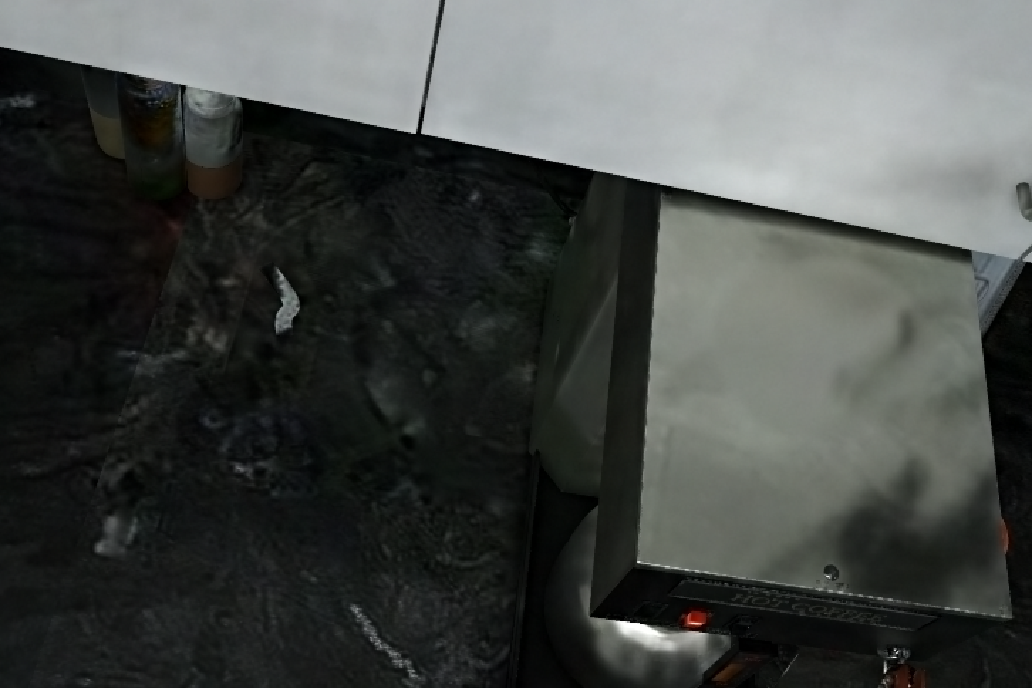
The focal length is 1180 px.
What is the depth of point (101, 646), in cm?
92.1
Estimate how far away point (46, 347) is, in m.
1.034
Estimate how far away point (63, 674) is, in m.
0.904
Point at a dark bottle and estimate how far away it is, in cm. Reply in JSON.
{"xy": [149, 127], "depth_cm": 104.3}
